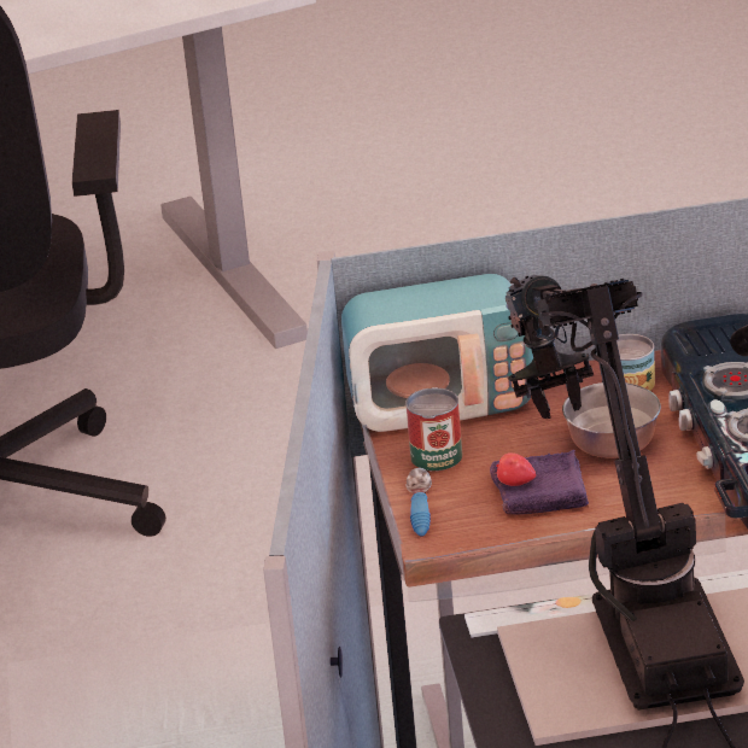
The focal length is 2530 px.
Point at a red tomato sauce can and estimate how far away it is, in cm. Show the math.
Pixel: (443, 450)
Opposite edges: (430, 388), (438, 470)
Apparent size = sqrt((438 - 430)^2 + (470 - 388)^2) = 82 px
Actual size: about 10.3 cm
Distance from the camera = focal length * actual size / apparent size = 2530 * 10.3 / 82 = 317.8 cm
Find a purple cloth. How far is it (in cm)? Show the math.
Pixel: (547, 496)
Opposite edges: (498, 489), (581, 478)
Apparent size = sqrt((581 - 498)^2 + (489 - 478)^2) = 84 px
Actual size: about 10.1 cm
Distance from the camera = focal length * actual size / apparent size = 2530 * 10.1 / 84 = 304.2 cm
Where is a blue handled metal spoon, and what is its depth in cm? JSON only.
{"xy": [418, 512], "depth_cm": 303.1}
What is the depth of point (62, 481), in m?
4.343
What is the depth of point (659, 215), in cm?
325.2
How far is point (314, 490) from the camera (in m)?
2.950
